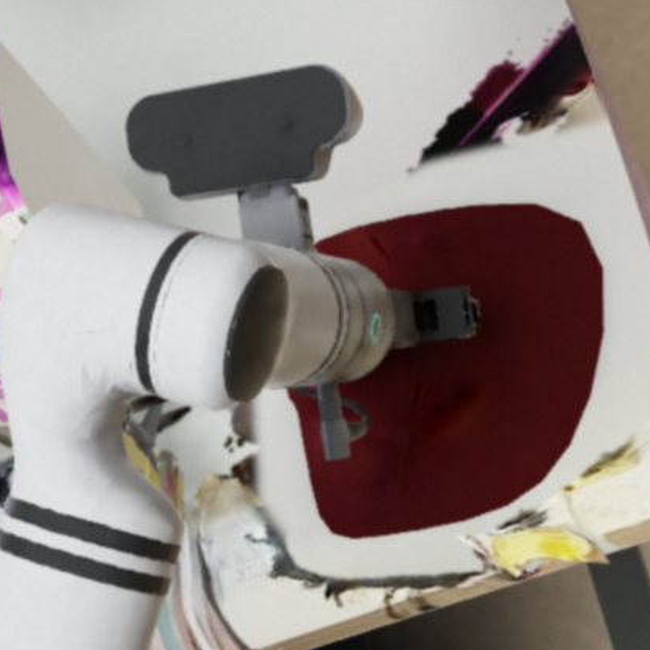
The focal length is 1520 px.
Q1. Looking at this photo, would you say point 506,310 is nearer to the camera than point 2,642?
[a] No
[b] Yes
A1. a

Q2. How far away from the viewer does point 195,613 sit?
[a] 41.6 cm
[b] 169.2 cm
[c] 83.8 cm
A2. c

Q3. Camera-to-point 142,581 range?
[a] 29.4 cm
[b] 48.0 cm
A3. b

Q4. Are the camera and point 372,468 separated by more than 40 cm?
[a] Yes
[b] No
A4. a

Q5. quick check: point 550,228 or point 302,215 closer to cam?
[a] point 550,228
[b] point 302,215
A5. b

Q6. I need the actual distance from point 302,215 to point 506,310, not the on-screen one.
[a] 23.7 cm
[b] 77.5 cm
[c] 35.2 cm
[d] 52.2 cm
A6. a

